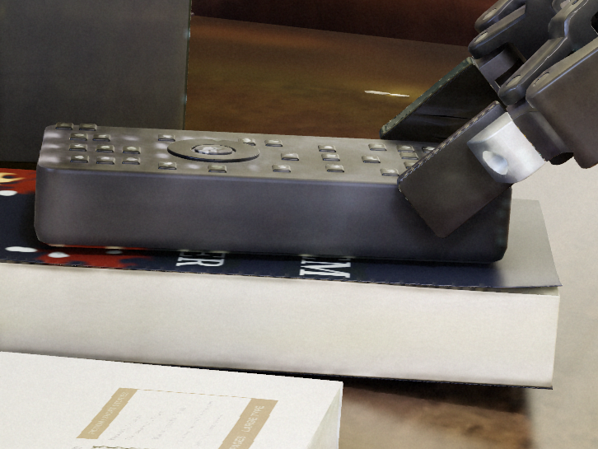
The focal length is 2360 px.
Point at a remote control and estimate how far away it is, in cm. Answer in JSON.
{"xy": [100, 175], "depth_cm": 66.0}
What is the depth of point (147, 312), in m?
0.662
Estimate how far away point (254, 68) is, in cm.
112.3
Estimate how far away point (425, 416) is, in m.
0.665
